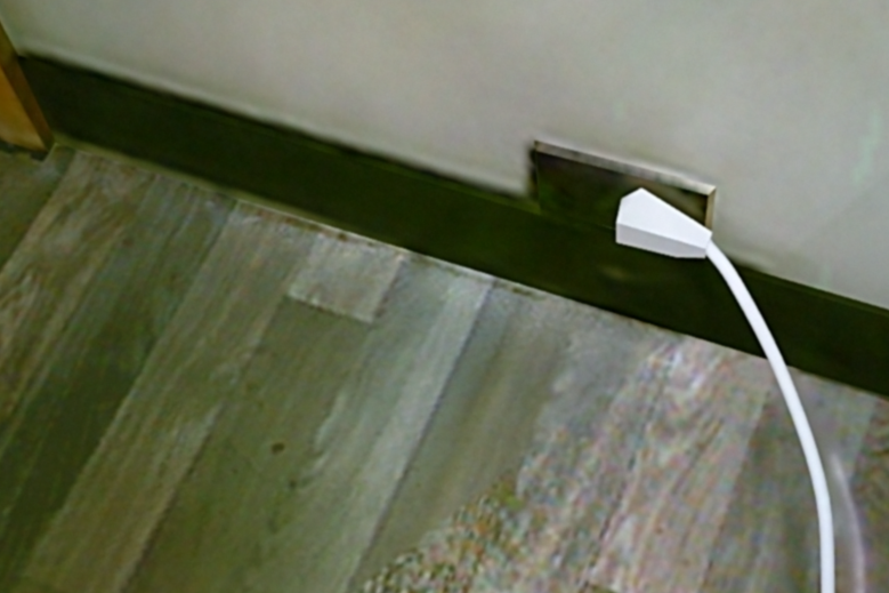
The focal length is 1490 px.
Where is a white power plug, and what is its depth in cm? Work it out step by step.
Position in the image: (657, 221)
Edge pixels: (618, 213), (710, 235)
Size in pixels = √((710 − 618)² + (235 − 213)²) = 95 px
Physical size ≈ 5.6 cm
Depth = focal length × physical size / size in pixels = 1490 × 5.6 / 95 = 87.8 cm
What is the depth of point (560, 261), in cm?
98.9
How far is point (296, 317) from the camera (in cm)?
102.6
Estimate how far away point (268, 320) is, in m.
1.02
